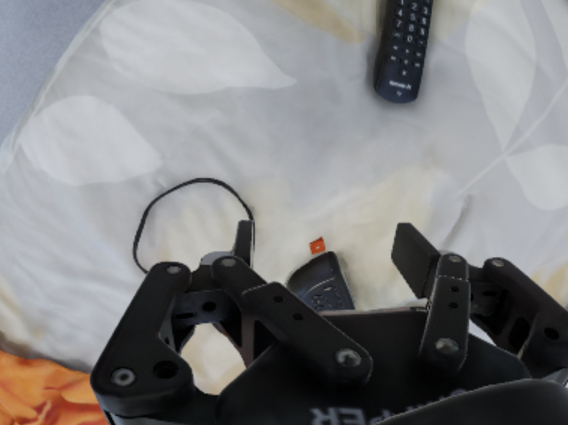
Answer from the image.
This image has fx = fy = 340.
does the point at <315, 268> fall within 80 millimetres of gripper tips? Nope
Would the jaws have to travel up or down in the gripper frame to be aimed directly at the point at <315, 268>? Down
